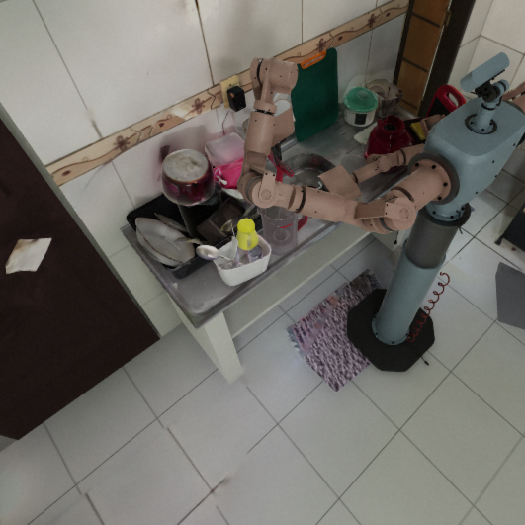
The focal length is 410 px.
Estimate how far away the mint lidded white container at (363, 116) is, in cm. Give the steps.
Real size ≈ 18.1 cm
Edges: (360, 87), (360, 126)
Size in the image = 126 − 87 = 39 px
Depth = focal length × real size / size in the image = 410 × 18.1 / 39 = 190.3 cm
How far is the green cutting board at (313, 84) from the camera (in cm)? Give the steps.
Real size ≈ 36.7 cm
Edges: (313, 56), (315, 134)
Size in the image = √((315 − 313)² + (134 − 56)²) = 78 px
Depth = focal length × real size / size in the image = 410 × 36.7 / 78 = 192.9 cm
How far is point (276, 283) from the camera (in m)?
2.08
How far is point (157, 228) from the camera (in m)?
1.59
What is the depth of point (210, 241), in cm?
154.2
